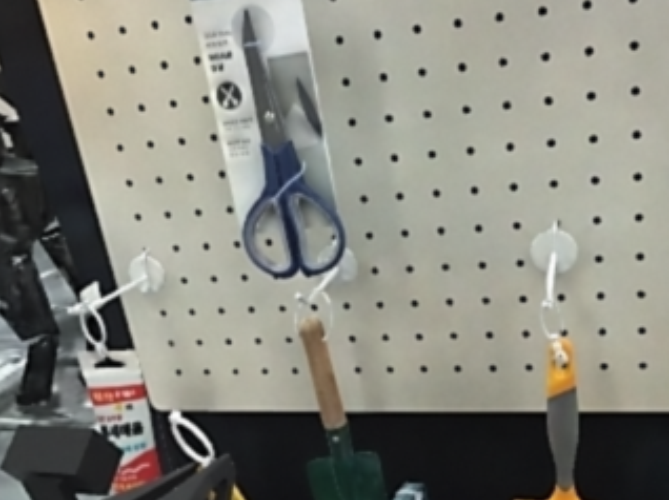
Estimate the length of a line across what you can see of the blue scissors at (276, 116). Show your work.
Real size ≈ 7.2 cm
Edges: (218, 128), (319, 109)
Size in the image = √((319 − 218)² + (128 − 109)²) = 103 px
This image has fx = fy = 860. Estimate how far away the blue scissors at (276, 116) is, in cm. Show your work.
Distance = focal length × real size ÷ size in the image = 860 × 7.2 ÷ 103 = 60.1 cm
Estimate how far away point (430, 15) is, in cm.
59.5
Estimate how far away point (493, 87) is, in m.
0.603
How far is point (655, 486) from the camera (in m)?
0.827
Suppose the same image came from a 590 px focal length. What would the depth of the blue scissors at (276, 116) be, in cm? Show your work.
Distance = focal length × real size ÷ size in the image = 590 × 7.2 ÷ 103 = 41.2 cm
